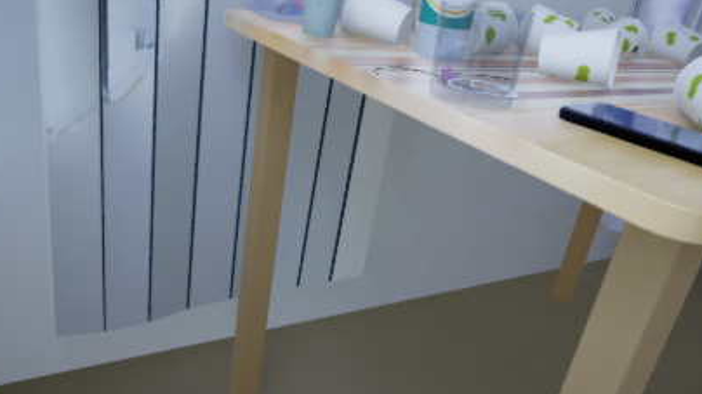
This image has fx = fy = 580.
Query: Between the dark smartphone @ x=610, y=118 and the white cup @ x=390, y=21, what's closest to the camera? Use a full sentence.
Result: Of the two, the dark smartphone @ x=610, y=118 and the white cup @ x=390, y=21, the one nearest the camera is the dark smartphone.
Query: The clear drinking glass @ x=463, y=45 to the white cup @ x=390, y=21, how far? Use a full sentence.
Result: Going straight from the clear drinking glass @ x=463, y=45 to the white cup @ x=390, y=21 covers 11.4 in.
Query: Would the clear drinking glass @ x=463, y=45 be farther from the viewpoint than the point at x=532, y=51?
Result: No.
